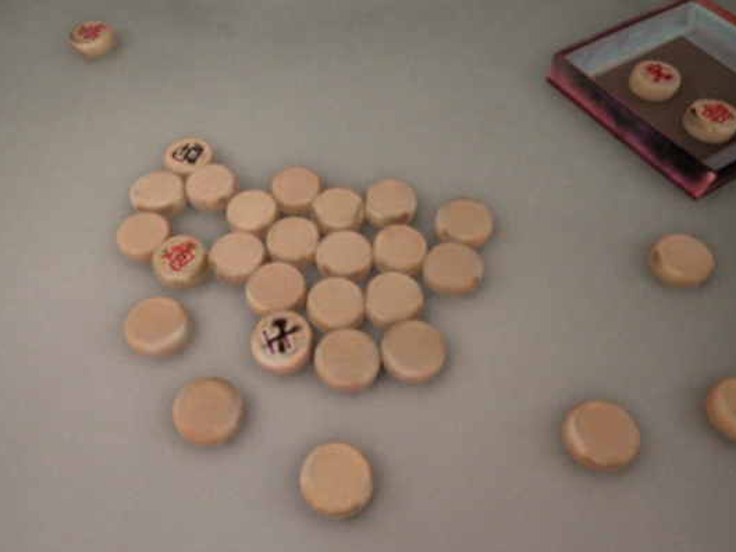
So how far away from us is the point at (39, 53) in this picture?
35.0 cm
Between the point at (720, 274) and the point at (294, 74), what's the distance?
25.8 cm
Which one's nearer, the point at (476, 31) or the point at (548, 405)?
the point at (548, 405)
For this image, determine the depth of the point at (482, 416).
22.8 cm
